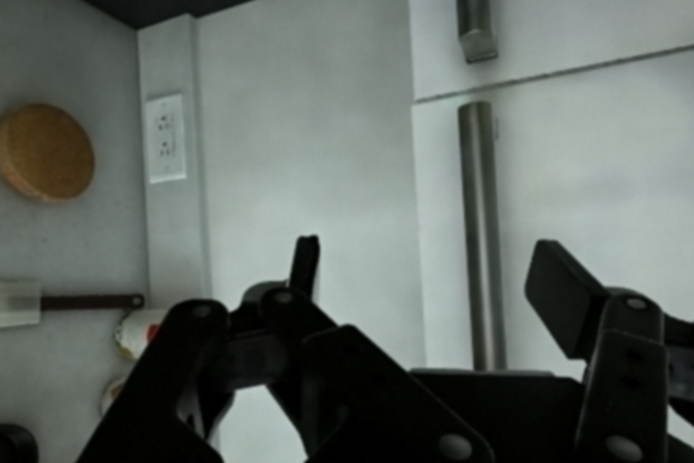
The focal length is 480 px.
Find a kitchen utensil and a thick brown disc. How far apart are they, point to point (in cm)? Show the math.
Kitchen utensil: pixel (15, 299), depth ≈ 55.0 cm
Thick brown disc: pixel (65, 152), depth ≈ 59.5 cm
Gap in the image plane ≈ 18.1 cm
Depth gap = 59.5 − 55.0 = 4.5 cm
Distance = √(gap in the image plane² + depth gap²) = √(18.1² + 4.5²) = 18.7 cm
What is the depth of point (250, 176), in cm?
69.9
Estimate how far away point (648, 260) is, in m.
0.225
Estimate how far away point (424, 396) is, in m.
0.082
